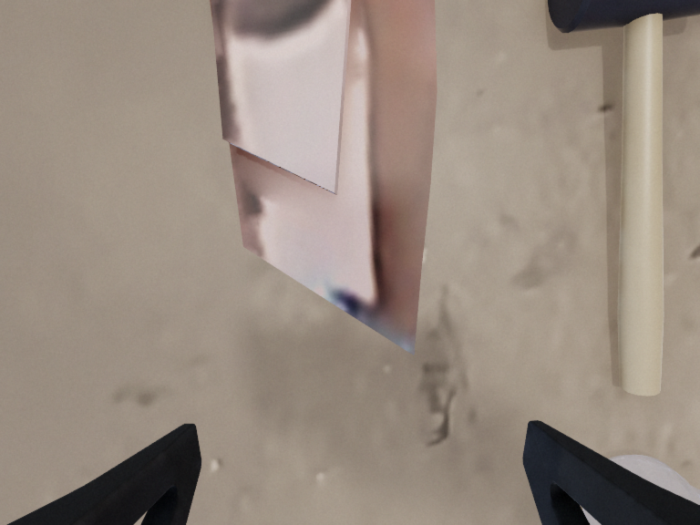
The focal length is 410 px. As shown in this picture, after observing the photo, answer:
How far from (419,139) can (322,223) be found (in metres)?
0.047

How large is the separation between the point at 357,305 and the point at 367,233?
2.8 centimetres

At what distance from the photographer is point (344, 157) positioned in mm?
151

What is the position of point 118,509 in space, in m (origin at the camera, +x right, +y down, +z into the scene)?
(-0.042, 0.044, 0.074)

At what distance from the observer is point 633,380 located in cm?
28.0

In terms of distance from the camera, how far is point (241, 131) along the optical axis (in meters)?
0.132

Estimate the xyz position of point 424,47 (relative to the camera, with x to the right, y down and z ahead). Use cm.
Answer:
(2.6, -7.6, 14.6)

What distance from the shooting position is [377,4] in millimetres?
144

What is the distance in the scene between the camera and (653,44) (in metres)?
0.239

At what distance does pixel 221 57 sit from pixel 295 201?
0.052 meters

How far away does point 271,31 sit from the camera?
0.128 metres

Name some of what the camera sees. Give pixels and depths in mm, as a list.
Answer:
- pale pink slab (303, 102): 131 mm
- mallet (637, 204): 258 mm

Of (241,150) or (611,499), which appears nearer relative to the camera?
(611,499)

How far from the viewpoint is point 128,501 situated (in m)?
0.077

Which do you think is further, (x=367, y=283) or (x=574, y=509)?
(x=367, y=283)

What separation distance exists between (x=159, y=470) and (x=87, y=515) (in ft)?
0.072

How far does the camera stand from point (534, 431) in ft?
0.339

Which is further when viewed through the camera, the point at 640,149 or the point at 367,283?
the point at 640,149
